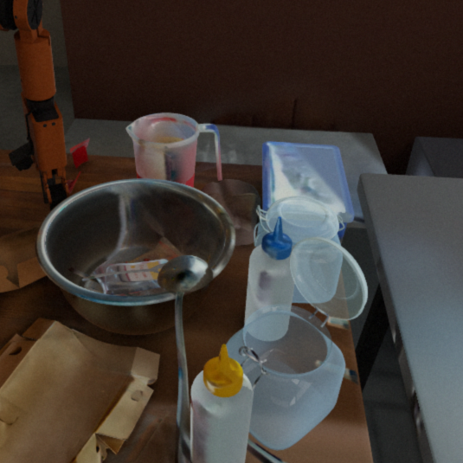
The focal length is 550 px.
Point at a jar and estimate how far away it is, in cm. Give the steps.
Position in the image: (290, 381)
Opposite edges: (254, 312), (343, 374)
Apparent span = √((343 − 254)² + (374 − 312)²) = 108 px
True span ≈ 10.7 cm
Distance from the camera = focal length × true span / apparent span = 550 × 10.7 / 108 = 54.5 cm
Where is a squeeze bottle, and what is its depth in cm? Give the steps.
Position in the image: (214, 421)
Opposite edges: (190, 425), (249, 429)
Apparent span = √((249 − 190)² + (429 − 425)²) = 59 px
True span ≈ 5.4 cm
Distance from the camera = focal length × true span / apparent span = 550 × 5.4 / 59 = 50.3 cm
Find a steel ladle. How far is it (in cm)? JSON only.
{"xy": [177, 274], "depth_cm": 61.6}
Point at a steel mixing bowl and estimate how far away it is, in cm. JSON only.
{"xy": [160, 210], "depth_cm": 82.0}
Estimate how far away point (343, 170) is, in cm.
88.4
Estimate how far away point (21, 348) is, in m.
0.67
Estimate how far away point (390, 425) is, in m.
1.28
